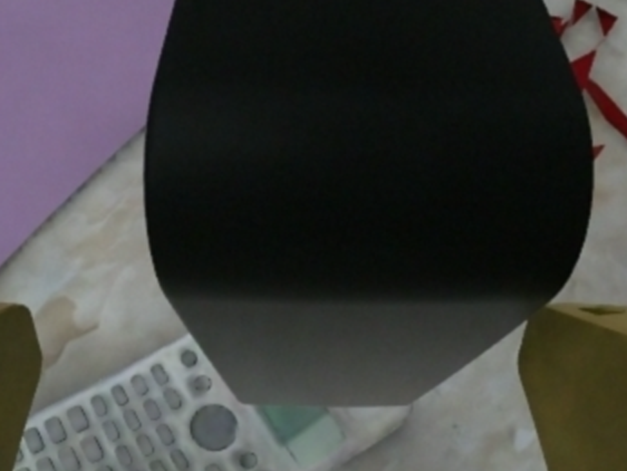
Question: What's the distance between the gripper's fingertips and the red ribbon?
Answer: 28.7 cm

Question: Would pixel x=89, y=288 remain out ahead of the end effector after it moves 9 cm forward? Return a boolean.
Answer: True

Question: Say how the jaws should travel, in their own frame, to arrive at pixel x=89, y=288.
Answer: 9.0 cm to the left; 7.2 cm down; 13.6 cm forward

